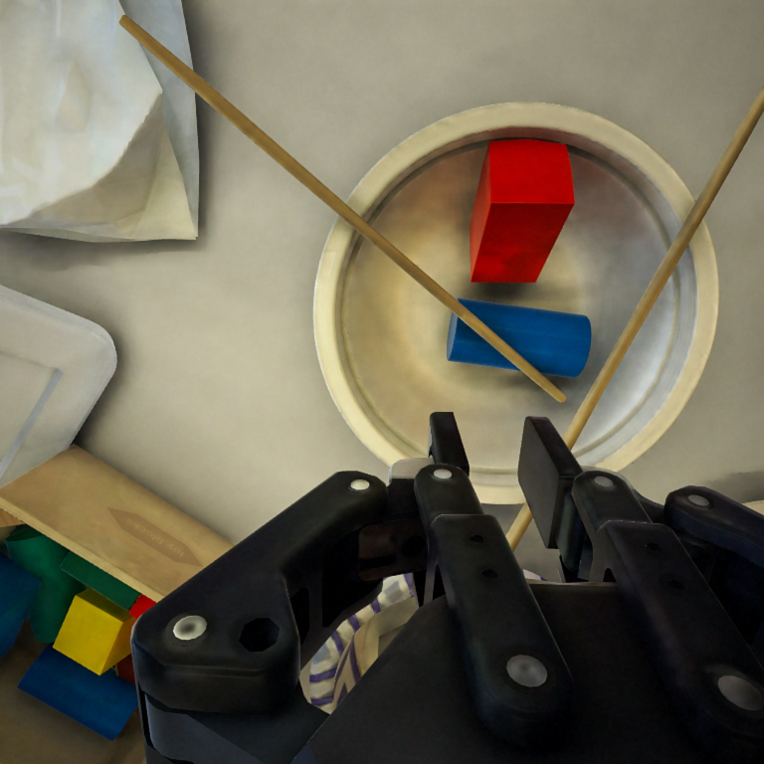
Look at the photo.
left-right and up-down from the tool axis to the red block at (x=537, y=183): right by 2 centimetres / up by 7 centimetres
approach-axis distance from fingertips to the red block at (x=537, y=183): 6 centimetres
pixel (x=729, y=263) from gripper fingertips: 18 centimetres
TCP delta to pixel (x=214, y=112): left by 11 centimetres / up by 10 centimetres / forward by 13 centimetres
